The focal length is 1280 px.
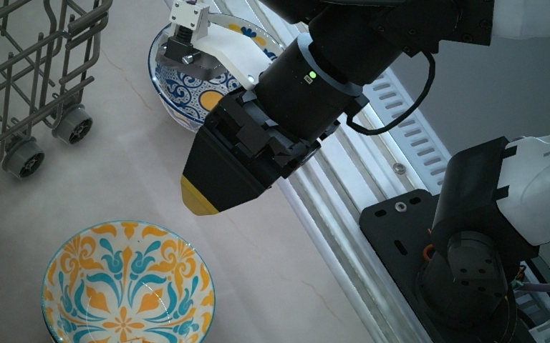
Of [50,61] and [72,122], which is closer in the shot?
[50,61]

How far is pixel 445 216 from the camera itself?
0.908 m

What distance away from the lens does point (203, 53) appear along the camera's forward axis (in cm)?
86.4

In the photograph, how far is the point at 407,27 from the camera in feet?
2.494

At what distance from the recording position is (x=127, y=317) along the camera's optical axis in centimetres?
93.3

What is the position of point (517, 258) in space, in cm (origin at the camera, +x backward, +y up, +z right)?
(-91.9, -6.2, 17.3)

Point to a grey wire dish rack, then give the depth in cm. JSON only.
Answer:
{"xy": [74, 112], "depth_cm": 102.2}

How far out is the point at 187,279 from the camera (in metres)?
0.926

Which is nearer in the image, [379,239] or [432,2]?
[432,2]

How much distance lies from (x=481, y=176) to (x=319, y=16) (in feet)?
0.581

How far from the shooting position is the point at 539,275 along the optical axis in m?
1.133

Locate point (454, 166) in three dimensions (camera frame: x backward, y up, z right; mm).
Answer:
(-940, 3, 131)

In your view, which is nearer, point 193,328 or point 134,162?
point 193,328

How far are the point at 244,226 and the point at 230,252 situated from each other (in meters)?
0.028

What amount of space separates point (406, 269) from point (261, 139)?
0.829 feet

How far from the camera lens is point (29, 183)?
1015mm

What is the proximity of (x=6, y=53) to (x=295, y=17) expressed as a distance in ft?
1.215

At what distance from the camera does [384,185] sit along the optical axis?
1092 millimetres
